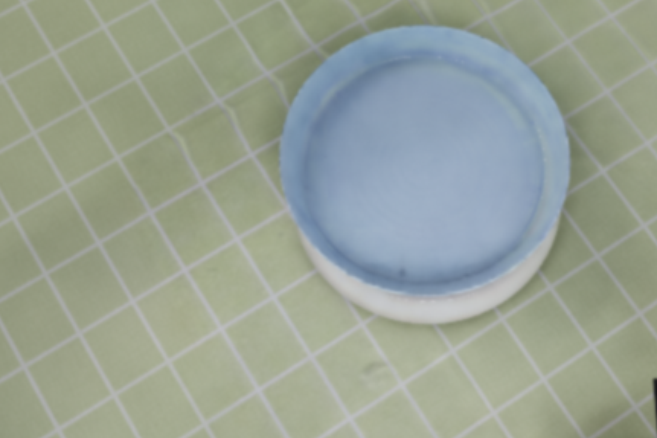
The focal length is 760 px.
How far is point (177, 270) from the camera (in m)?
0.50
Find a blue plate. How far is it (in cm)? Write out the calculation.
Position in the image: (461, 156)
Edges: (279, 161), (569, 161)
Span in pixels = 569 - 279 = 290 px
Actual span: about 18.6 cm
Depth = focal length * actual span / span in pixels = 760 * 18.6 / 290 = 48.7 cm
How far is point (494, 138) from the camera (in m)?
0.51
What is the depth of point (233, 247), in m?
0.51
